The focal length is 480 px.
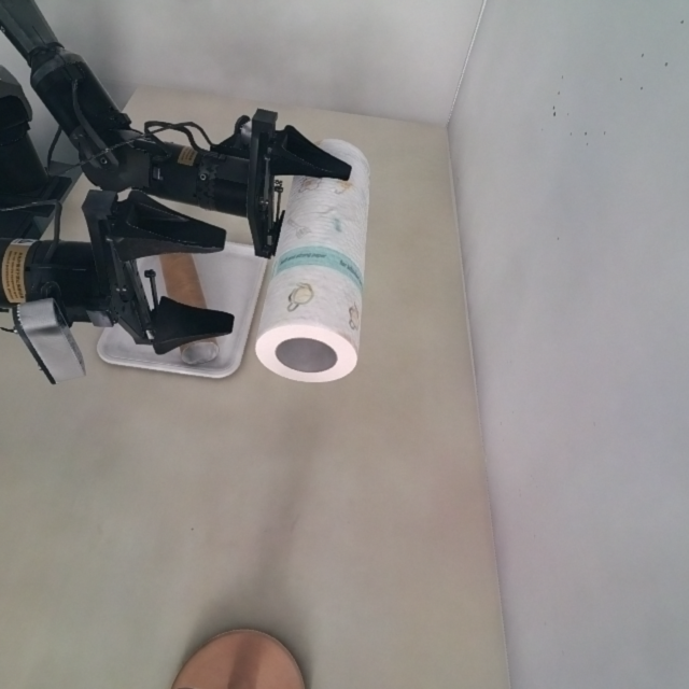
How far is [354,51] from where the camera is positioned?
1.009 m

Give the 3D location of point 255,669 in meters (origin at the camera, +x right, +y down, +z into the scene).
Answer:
(-0.085, 0.311, 0.464)

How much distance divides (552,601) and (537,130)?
1.738 feet

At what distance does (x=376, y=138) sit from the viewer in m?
1.070

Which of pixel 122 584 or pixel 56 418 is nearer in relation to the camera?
pixel 122 584

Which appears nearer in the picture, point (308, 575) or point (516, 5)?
point (308, 575)

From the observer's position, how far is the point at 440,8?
3.076ft

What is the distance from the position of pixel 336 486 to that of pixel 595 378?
32.6cm

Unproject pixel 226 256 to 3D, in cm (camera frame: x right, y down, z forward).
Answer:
(-19.5, -14.6, 80.3)

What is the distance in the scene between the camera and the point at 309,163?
45.4cm

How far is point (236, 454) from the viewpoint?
0.609 m

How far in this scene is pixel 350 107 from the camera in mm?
1105

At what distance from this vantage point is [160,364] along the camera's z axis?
2.160ft

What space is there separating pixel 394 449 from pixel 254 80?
880 mm

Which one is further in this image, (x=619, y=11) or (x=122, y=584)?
(x=122, y=584)

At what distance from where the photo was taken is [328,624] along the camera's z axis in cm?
51.2

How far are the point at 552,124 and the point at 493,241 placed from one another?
0.606 ft
